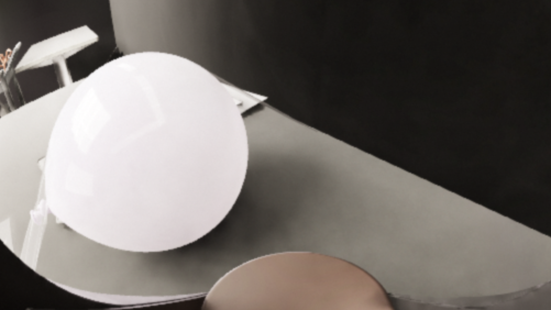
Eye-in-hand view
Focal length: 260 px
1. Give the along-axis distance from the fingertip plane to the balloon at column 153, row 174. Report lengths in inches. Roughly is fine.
The balloon at column 153, row 174: 2 inches.
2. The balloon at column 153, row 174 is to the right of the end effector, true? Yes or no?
no
